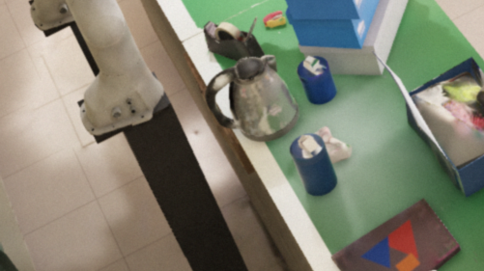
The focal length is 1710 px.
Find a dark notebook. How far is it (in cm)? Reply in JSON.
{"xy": [375, 257], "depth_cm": 392.9}
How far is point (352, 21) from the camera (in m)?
4.21
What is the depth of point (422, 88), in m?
4.16
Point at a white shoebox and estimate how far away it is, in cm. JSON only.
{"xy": [382, 36], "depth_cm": 435.0}
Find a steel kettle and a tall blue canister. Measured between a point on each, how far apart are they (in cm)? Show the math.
Steel kettle: at (247, 81), depth ≈ 420.1 cm
Tall blue canister: at (313, 182), depth ≈ 409.1 cm
Difference in the image plane ≈ 29.1 cm
Depth difference = 420.1 − 409.1 = 11.0 cm
Straight-line distance = √(difference in the image plane² + depth difference²) = √(29.1² + 11.0²) = 31.1 cm
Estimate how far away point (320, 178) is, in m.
4.08
